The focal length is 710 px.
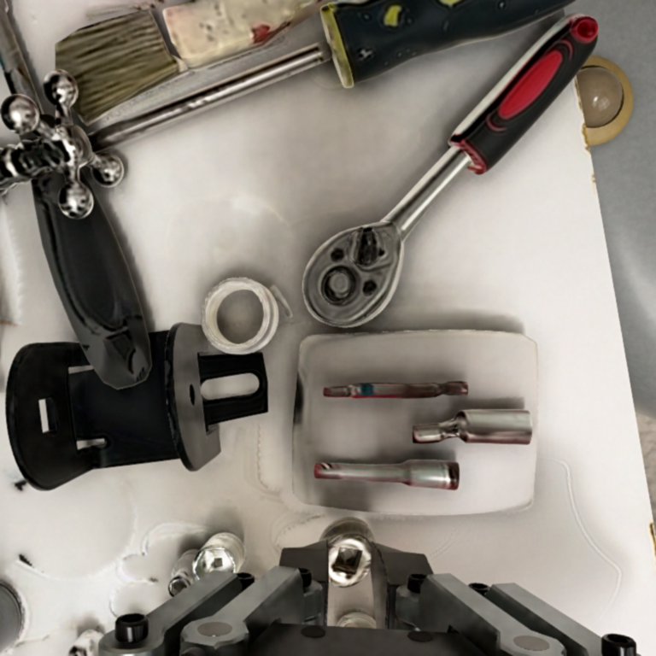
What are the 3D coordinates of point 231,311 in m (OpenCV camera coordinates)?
(-0.037, -0.006, 0.272)

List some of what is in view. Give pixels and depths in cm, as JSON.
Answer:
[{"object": "silver socket adapter", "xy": [496, 425], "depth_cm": 23.5}, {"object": "ratchet wrench", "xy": [369, 254], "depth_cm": 25.1}, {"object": "chrome tap", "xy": [40, 153], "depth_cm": 24.6}, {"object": "black bracket", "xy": [130, 435], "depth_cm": 27.0}]

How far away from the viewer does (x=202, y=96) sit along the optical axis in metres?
0.26

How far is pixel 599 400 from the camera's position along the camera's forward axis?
0.27 meters

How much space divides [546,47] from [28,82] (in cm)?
19.0

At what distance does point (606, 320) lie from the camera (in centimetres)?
27.1

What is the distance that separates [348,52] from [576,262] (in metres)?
0.12

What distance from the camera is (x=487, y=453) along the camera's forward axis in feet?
0.81

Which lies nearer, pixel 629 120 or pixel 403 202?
pixel 403 202

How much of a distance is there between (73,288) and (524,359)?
0.529ft

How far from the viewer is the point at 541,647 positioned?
115mm

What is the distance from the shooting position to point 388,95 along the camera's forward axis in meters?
0.27

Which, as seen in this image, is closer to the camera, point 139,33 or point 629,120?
point 139,33

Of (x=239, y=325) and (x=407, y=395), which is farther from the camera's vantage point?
(x=239, y=325)

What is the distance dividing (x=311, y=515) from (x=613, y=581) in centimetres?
11.8

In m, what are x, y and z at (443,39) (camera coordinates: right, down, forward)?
(0.042, -0.104, 0.255)

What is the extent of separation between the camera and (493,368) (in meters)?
0.25

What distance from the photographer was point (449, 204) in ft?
0.89
